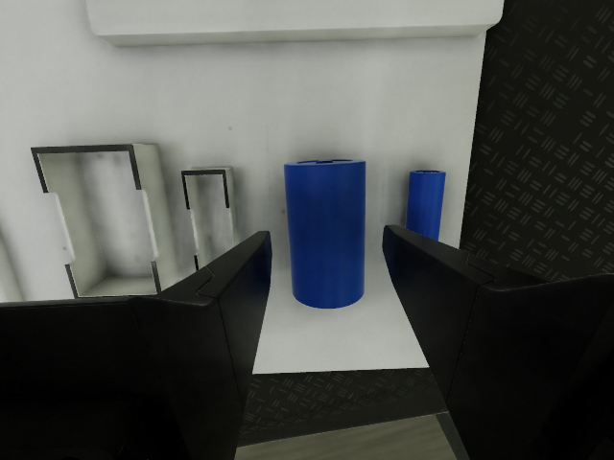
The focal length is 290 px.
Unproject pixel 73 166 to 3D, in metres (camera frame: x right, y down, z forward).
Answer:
(-0.103, -0.028, 0.127)

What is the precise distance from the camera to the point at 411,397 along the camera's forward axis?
18.5cm

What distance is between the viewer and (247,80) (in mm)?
122

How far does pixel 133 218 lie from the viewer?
0.452 feet

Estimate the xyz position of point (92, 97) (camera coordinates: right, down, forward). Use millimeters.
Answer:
(-92, -57, 123)

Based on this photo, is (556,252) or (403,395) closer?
(556,252)

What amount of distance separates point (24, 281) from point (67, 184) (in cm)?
6.6

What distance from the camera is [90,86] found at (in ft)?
0.400

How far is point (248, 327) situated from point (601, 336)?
0.068m

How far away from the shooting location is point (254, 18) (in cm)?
10.4

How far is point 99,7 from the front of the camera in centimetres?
10.2

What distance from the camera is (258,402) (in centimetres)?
17.9

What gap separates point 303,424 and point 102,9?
9.56 inches

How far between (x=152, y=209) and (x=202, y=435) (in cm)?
9.7

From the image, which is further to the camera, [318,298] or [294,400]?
[294,400]

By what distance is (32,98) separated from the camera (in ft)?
0.403

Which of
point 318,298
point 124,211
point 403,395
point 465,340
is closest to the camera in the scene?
point 465,340
